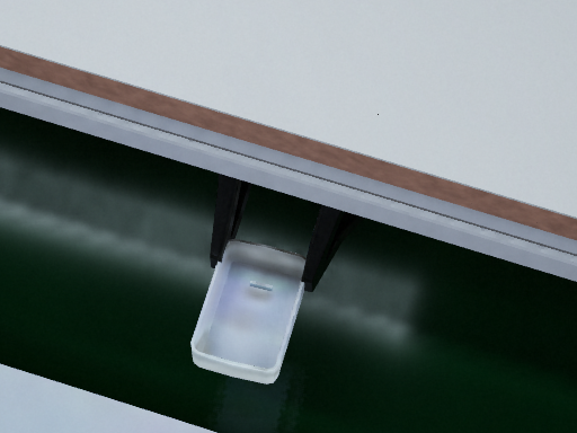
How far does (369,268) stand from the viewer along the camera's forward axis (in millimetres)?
1174

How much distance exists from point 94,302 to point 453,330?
0.165m

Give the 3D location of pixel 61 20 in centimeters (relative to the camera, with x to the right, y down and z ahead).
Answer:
(-6.7, -5.8, 75.4)

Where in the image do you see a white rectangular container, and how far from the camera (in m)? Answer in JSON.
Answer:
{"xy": [253, 321], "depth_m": 1.105}

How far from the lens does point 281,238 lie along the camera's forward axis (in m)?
1.181

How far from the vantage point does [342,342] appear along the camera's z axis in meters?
1.159

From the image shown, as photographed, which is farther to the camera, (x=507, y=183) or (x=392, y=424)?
(x=392, y=424)

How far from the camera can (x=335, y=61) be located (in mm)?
748

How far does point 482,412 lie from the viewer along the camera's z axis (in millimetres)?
1144

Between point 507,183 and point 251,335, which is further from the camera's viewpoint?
point 251,335

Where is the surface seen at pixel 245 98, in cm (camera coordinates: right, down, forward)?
(-1.3, -3.4, 74.3)

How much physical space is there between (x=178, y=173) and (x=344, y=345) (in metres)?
0.117

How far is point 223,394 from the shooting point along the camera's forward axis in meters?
1.147

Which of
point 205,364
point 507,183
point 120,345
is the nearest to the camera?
point 507,183

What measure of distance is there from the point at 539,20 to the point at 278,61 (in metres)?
0.078

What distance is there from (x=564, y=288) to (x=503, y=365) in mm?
49

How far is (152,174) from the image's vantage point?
1195mm

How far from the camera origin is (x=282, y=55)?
2.458 ft
